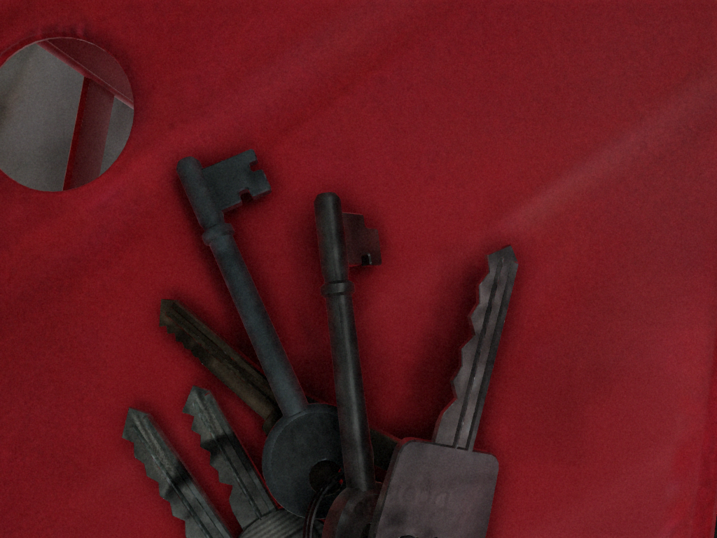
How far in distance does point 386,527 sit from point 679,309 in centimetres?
6.7

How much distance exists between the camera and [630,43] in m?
0.12

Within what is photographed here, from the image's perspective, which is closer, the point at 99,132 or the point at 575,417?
the point at 575,417

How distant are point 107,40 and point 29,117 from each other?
543mm

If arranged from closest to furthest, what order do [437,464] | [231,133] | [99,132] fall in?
[437,464] < [231,133] < [99,132]

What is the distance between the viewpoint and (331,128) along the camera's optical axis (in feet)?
0.41

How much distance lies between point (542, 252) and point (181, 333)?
0.229 ft

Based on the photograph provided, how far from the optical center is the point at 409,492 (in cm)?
10.3

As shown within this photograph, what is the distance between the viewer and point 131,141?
126 millimetres

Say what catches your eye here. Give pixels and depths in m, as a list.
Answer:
- keys (309, 440): 0.110 m

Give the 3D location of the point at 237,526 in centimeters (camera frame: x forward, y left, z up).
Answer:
(12.0, 2.3, -4.8)

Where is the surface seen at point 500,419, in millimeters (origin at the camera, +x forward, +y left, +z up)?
(118, -26, -28)

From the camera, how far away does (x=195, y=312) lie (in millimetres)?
121

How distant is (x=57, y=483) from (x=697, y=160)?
0.14 metres

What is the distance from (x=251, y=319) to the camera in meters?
0.11

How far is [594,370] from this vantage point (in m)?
0.12

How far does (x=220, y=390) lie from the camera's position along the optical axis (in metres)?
0.12
